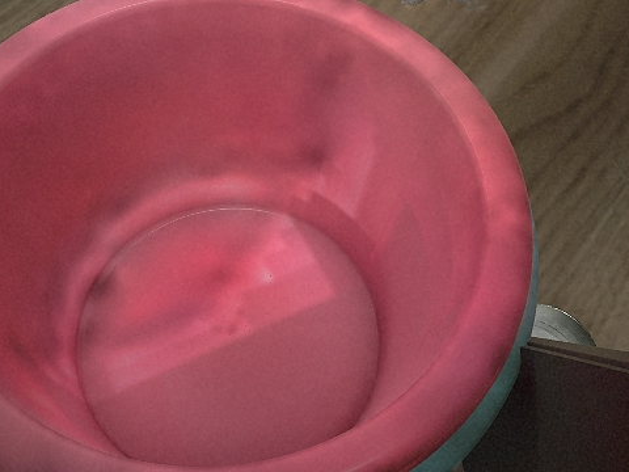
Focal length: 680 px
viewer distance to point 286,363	112 mm.
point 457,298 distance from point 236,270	52 mm.
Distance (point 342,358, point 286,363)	9 mm.
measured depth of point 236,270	119 mm.
